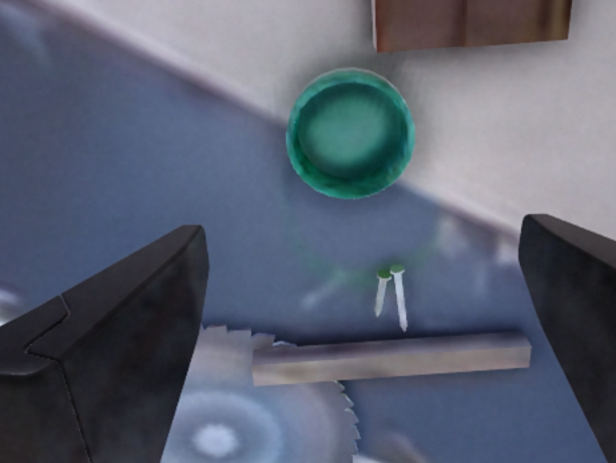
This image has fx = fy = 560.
What's the range from the camera to the green bottle cap at (373, 125)? Report lengths in cm. Reply in plain English. -> Somewhere near 17.4 centimetres.
Tell me how far into the scene the wooden stick at (346, 355) sits, measured from the camera. Report lengths in cm. Reply in plain English. -> Maybe 20.6 centimetres.
How about the green bottle cap at (373, 125), does it exceed 2.1 centimetres across? True or false? -> true
What's the straight distance from the green bottle cap at (373, 125) over to the wooden stick at (346, 355)? Report lengths in cm. Reply in plain English. -> That's roughly 8.6 centimetres.
